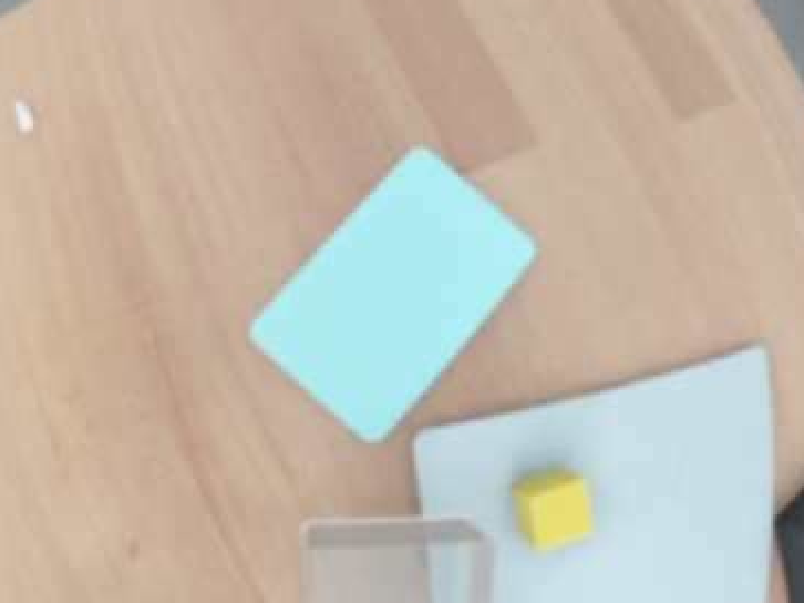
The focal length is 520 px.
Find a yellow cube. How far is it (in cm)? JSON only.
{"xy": [561, 508], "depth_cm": 17.3}
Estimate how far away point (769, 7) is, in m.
1.107
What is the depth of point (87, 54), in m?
0.229
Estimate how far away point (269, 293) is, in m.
0.213
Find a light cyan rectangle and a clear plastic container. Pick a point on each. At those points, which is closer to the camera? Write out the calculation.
Light cyan rectangle: at (379, 353), depth ≈ 20.8 cm
Clear plastic container: at (348, 590), depth ≈ 15.0 cm
Compare the depths: 15.0 < 20.8
Closer to the camera: clear plastic container
